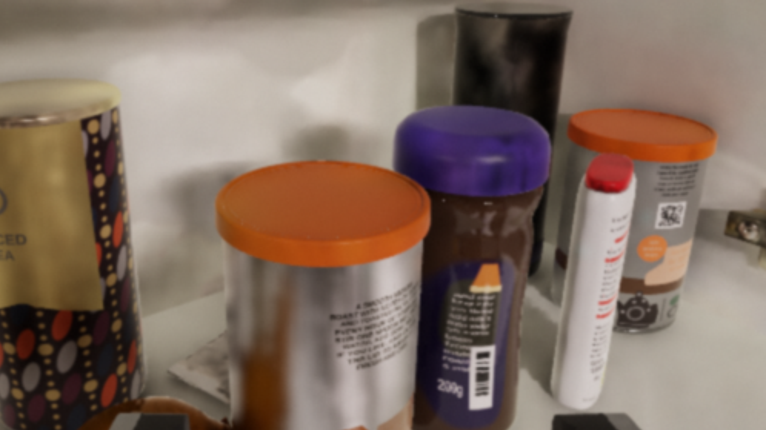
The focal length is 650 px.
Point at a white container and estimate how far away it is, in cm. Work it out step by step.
Pixel: (594, 264)
Edges: (570, 407), (613, 153)
Span in pixels = √((613 − 570)² + (407 − 153)²) = 258 px
Actual span ≈ 12.4 cm
Depth = focal length × actual span / span in pixels = 650 × 12.4 / 258 = 31.2 cm
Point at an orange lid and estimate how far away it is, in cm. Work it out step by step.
Pixel: (360, 203)
Edges: (215, 213), (430, 213)
Span in pixels = 430 − 215 = 215 px
Actual span ≈ 7.1 cm
Depth = focal length × actual span / span in pixels = 650 × 7.1 / 215 = 21.5 cm
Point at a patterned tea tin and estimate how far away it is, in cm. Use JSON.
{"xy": [54, 357], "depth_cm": 28.7}
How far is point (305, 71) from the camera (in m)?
0.416
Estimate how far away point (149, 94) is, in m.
0.359
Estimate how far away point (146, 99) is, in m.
0.359
